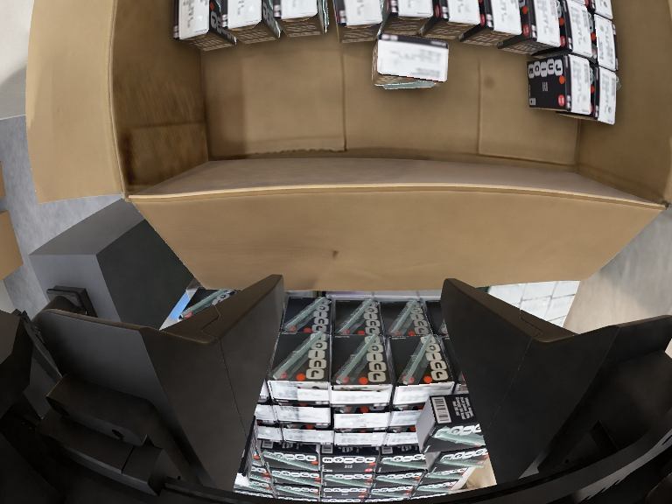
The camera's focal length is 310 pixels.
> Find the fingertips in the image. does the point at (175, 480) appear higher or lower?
lower
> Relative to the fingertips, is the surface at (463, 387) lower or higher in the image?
lower
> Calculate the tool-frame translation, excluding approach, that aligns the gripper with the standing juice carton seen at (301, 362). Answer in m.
0.039 m to the left; 0.116 m down
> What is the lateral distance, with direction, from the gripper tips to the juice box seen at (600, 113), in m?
0.218 m to the right
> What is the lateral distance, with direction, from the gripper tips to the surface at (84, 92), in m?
0.163 m to the left
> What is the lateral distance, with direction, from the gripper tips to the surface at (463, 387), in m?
0.096 m to the right
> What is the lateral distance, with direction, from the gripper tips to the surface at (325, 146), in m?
0.022 m to the left
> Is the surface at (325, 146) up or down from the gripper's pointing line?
up
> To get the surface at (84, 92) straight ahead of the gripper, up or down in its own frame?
up
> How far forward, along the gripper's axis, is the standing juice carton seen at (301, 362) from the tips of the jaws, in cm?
approx. 8.7 cm
